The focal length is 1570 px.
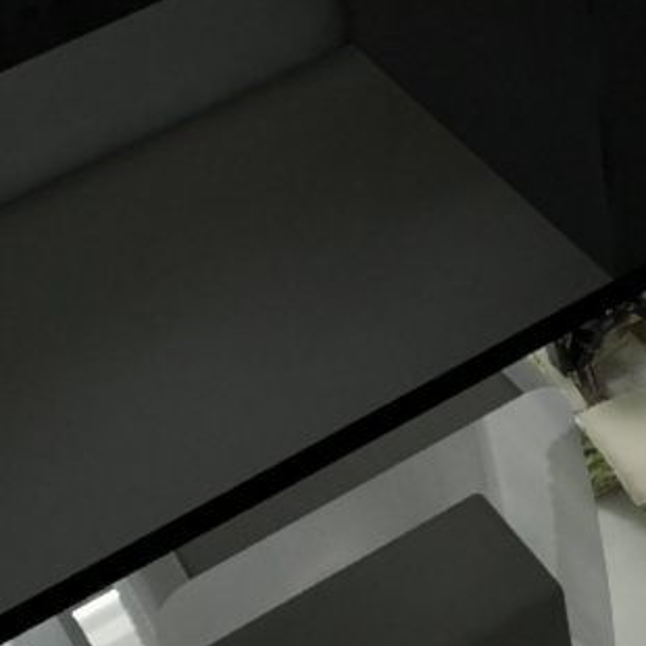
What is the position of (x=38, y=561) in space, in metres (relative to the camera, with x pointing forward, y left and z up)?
(0.696, 0.125, -0.105)

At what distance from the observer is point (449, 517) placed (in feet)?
3.094

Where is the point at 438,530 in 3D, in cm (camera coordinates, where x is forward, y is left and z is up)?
(93.8, -6.9, -12.5)

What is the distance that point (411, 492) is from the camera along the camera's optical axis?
3.218 feet

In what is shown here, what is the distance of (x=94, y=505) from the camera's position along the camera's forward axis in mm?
713

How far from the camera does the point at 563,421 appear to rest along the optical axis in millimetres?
817

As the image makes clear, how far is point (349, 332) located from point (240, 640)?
24.2cm

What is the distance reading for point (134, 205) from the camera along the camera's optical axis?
866 mm

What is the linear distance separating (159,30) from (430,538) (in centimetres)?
33.3

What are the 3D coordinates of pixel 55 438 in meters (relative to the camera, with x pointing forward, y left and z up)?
(0.749, 0.126, -0.055)

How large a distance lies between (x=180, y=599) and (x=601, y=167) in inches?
14.94

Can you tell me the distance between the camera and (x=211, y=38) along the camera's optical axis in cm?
89.3

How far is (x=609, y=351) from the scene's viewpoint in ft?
5.050

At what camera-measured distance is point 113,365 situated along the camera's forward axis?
77.7 cm

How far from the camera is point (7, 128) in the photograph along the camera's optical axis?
86.6 centimetres
